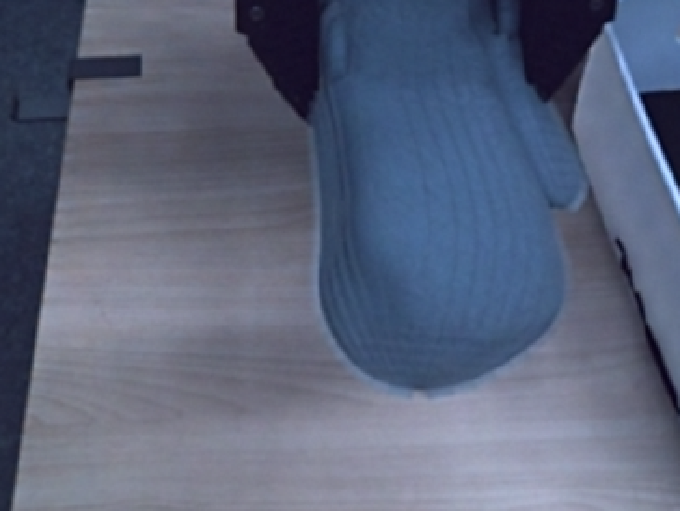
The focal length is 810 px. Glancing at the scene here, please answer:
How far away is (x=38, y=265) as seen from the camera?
3.791ft

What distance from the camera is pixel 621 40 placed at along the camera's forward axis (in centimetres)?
46.7

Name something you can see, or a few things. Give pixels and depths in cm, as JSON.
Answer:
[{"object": "black glove", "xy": [660, 364], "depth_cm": 40.3}, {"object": "grey mitten", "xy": [476, 258], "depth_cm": 25.3}]

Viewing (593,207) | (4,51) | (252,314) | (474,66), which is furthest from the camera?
(4,51)

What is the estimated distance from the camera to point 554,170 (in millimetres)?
292

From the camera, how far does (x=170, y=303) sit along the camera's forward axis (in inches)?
16.41

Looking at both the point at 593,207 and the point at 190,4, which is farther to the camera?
the point at 190,4

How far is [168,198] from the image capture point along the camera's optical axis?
17.86 inches

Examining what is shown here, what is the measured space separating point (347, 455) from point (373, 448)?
1.3 cm

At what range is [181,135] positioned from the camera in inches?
18.93

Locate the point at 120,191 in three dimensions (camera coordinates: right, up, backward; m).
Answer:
(-0.124, 0.036, -0.454)

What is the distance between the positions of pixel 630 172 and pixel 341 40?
0.631ft

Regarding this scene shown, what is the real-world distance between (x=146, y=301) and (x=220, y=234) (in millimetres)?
55

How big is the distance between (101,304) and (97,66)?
0.571 ft

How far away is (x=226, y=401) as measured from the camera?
390mm

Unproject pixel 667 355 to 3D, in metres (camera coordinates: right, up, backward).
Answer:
(0.156, -0.047, -0.395)

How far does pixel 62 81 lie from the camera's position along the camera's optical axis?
136.2 centimetres

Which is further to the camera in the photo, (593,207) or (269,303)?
(593,207)
